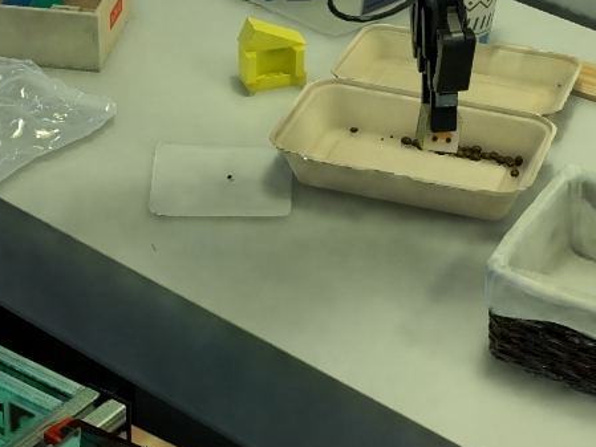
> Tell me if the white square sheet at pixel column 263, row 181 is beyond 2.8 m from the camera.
no
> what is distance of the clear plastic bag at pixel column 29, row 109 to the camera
1.66 m from the camera.
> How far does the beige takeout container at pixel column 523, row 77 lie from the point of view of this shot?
Close to 1.78 m.
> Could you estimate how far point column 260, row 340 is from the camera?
About 1.41 m.
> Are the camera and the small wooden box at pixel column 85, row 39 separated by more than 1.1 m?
yes
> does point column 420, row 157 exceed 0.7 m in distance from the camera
yes
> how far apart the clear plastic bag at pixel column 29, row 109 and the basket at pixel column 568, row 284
That's roughly 0.54 m.
